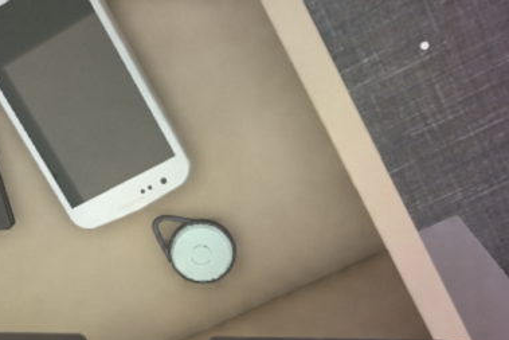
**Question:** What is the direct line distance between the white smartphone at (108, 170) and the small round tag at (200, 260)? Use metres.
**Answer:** 0.063 m

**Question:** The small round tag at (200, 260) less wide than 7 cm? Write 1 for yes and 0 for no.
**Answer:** 1

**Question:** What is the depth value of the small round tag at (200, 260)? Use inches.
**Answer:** 13.6 in

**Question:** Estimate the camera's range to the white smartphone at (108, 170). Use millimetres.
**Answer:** 336 mm

